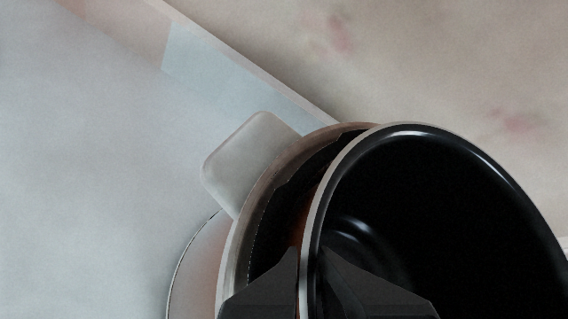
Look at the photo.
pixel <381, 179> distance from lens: 282 mm
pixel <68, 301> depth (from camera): 306 mm
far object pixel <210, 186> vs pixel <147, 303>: Pixel <147, 303>
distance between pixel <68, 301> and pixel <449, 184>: 352 mm
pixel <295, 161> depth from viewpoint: 229 mm
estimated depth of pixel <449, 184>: 269 mm
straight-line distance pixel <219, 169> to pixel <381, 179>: 148 mm
